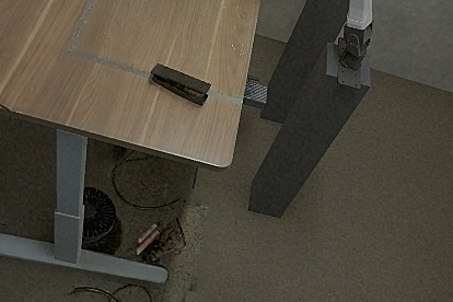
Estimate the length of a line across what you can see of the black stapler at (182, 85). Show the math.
Real size ≈ 15.7 cm
Edge pixels: (149, 72), (207, 95)
Size in the image = √((207 − 149)² + (95 − 72)²) = 62 px
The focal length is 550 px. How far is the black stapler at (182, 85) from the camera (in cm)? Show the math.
Depth = focal length × real size / size in the image = 550 × 15.7 / 62 = 139.3 cm
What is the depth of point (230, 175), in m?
2.351
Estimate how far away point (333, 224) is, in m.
2.345
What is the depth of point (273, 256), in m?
2.180
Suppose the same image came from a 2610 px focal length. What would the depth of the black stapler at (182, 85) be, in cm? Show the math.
Depth = focal length × real size / size in the image = 2610 × 15.7 / 62 = 660.9 cm
